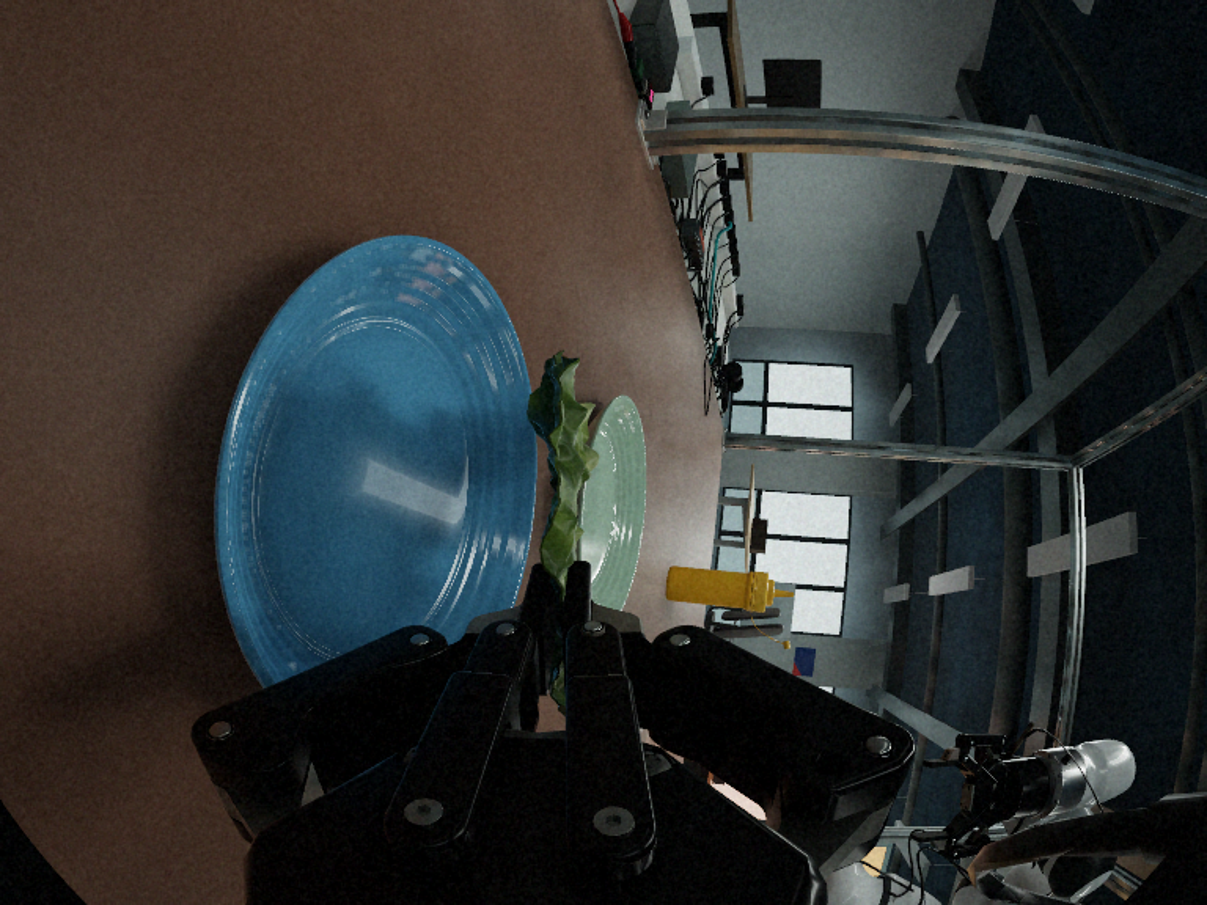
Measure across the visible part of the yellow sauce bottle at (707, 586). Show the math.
Physical size ~ 13.6 cm
Opposite edges: (666, 582), (750, 591)
Size in pixels = sqrt((750 - 666)**2 + (591 - 582)**2) = 84 px
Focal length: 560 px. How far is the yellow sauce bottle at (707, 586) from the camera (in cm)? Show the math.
Depth = focal length * physical size / size in pixels = 560 * 13.6 / 84 = 90.7 cm
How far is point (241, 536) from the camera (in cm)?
13.8
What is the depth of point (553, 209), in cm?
36.7
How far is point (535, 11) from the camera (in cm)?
30.0
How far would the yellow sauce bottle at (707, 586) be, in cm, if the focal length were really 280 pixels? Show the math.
Depth = focal length * physical size / size in pixels = 280 * 13.6 / 84 = 45.3 cm
